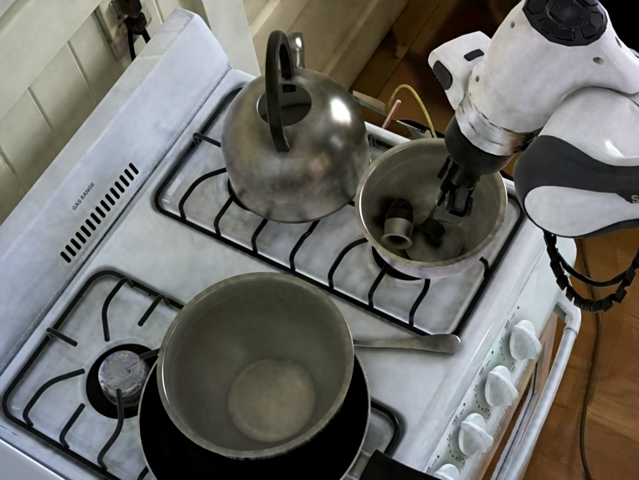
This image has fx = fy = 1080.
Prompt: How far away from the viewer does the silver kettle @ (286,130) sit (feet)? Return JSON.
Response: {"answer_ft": 4.2}

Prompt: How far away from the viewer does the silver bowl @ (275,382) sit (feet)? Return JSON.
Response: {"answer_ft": 4.2}

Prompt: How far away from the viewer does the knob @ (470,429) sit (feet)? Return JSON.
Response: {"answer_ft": 4.2}

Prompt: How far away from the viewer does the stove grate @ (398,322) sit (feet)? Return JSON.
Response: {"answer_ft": 4.3}

